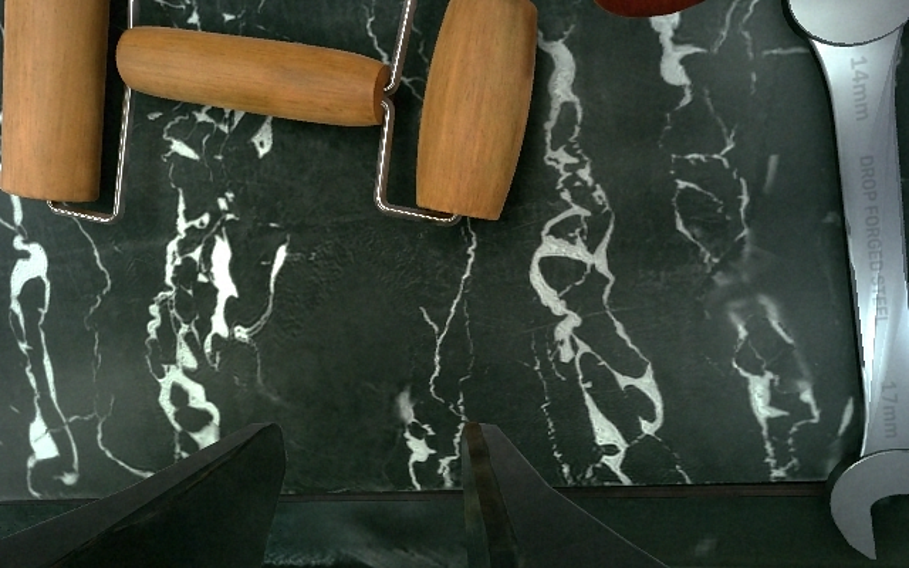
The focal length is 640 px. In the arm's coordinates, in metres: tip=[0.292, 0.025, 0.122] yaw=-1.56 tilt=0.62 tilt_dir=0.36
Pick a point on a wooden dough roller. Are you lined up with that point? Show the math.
Wooden dough roller: pixel (58, 108)
Going straight down, the gripper lands at: (485, 303)
Gap right in the picture ≈ -0.143 m
Gap up in the picture ≈ 0.066 m
Picture right, in the arm's axes = (cos(yaw), sin(yaw)) = (cos(-1.56), sin(-1.56)) = (0.011, -1.000)
Picture up, in the arm's axes = (-sin(yaw), cos(yaw)) = (1.000, 0.011)
Move = gap right × picture right + gap up × picture up = -0.143 × (0.011, -1.000) + 0.066 × (1.000, 0.011) = (0.064, 0.144) m
Goal = tip + move = (0.292, 0.025) + (0.064, 0.144) = (0.356, 0.169) m
Length of the move = √(0.064² + 0.144²) = 0.158 m
Lined up (within 0.02 m)? 0.158 ≥ 0.02, so no
